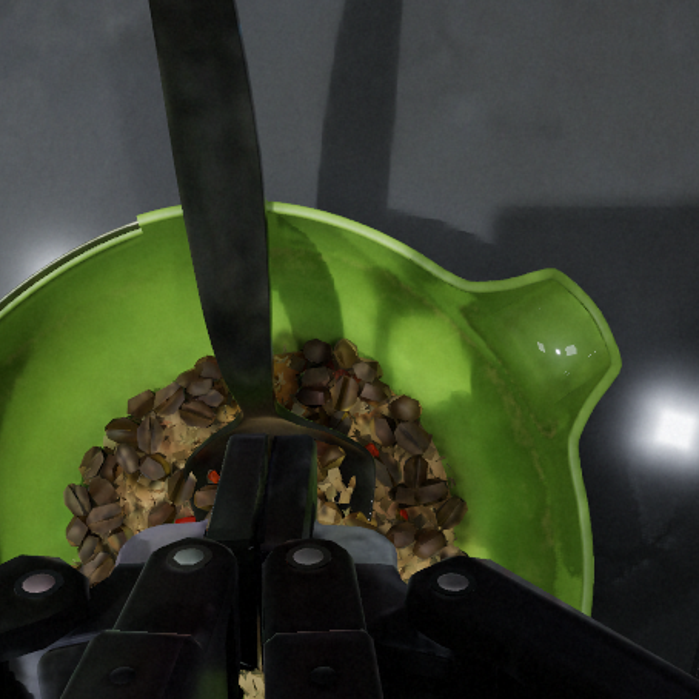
| the black ladle at pixel <224, 88> camera distance | 26.8 cm |
| the spot at pixel <692, 285> depth | 37.2 cm |
| the spot at pixel <45, 250> depth value | 38.1 cm |
| d(the black ladle at pixel <224, 88>, the spot at pixel <681, 636>) | 23.2 cm |
| the spot at pixel <630, 179> compared to the spot at pixel <297, 645>, nearer | the spot at pixel <297, 645> |
